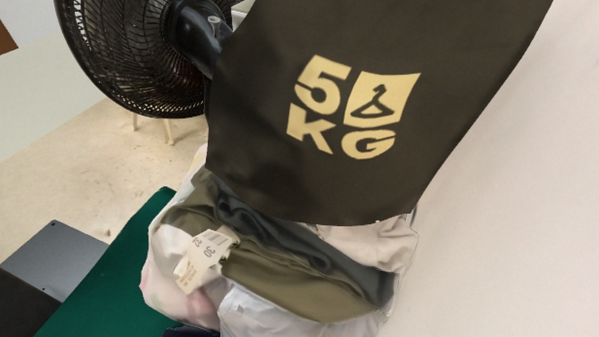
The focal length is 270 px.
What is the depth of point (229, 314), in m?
0.313
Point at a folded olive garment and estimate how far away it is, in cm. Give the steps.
Pixel: (266, 280)
Edge pixels: (186, 198), (335, 324)
Size in pixels = sqrt((335 - 186)^2 + (324 - 198)^2) = 195 px
Physical size: about 25.4 cm
Distance from the camera = focal length * physical size / size in pixels = 270 * 25.4 / 195 = 35.2 cm
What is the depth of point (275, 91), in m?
0.253
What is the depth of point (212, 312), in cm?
37.5
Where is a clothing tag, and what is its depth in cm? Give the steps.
Pixel: (208, 253)
Edge pixels: (179, 287), (217, 232)
Size in pixels = sqrt((217 - 179)^2 + (287 - 232)^2) = 67 px
Physical size: about 8.2 cm
Distance from the camera = focal length * physical size / size in pixels = 270 * 8.2 / 67 = 33.0 cm
